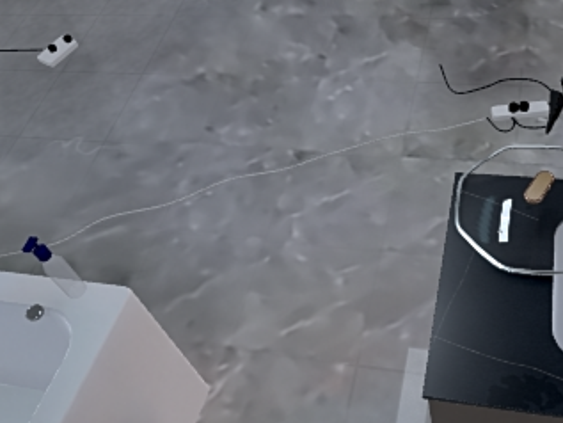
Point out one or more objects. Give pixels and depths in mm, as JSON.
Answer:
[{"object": "clear glass disc", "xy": [562, 215], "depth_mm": 1155}]

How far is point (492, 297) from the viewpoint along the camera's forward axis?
113.7cm

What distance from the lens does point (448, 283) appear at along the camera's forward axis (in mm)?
1176

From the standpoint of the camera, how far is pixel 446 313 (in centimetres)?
114.1

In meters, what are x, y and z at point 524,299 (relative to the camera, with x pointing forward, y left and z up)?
(1.119, -0.440, -0.154)

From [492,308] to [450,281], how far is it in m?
0.091

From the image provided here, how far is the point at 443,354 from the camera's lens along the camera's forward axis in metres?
1.098

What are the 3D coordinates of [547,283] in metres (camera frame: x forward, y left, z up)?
(1.126, -0.486, -0.128)

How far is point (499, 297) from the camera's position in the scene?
1.133 meters

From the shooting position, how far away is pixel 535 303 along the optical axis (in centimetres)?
111.0

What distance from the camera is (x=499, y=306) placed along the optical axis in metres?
1.123

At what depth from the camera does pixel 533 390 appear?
3.355 feet
